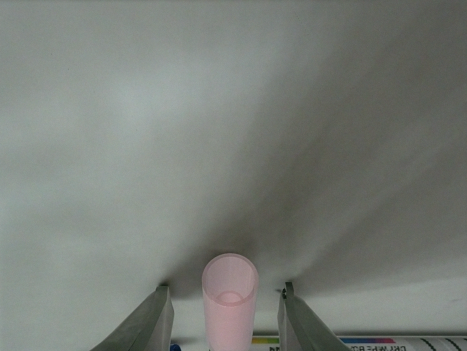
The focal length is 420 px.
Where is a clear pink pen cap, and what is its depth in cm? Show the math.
Location: (226, 271)
Edge pixels: (203, 302), (256, 302)
Apparent size = 256 - 203 = 53 px
True size ≈ 1.2 cm
Distance = focal length · true size / apparent size = 420 · 1.2 / 53 = 9.5 cm
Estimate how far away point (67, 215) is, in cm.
8.5
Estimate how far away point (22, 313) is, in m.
0.129
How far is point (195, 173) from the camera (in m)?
0.074
